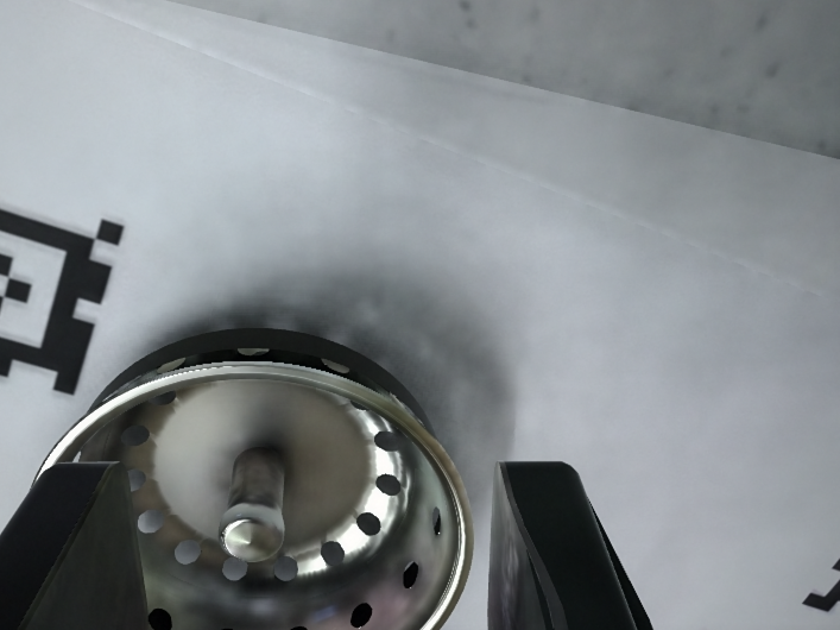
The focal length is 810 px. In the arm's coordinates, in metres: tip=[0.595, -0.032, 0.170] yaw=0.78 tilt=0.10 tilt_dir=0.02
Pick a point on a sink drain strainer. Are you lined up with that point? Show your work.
Sink drain strainer: pixel (277, 441)
Going straight down, the gripper lands at: (319, 233)
Gap right in the picture ~ -0.010 m
Gap up in the picture ~ -0.045 m
Picture right, in the arm's axes = (cos(yaw), sin(yaw)) = (cos(0.78), sin(0.78)) = (0.711, 0.703)
Picture up, in the arm's axes = (-sin(yaw), cos(yaw)) = (-0.703, 0.711)
Move = gap right * picture right + gap up * picture up = -0.010 * (0.711, 0.703) + (-0.045) * (-0.703, 0.711) = (0.025, -0.039) m
Target = tip + move = (0.595, -0.032) + (0.025, -0.039) = (0.620, -0.071) m
Distance to move = sqrt(0.025**2 + (-0.039)**2) = 0.046 m
Lined up (within 0.02 m)? 0.046 >= 0.02, so no
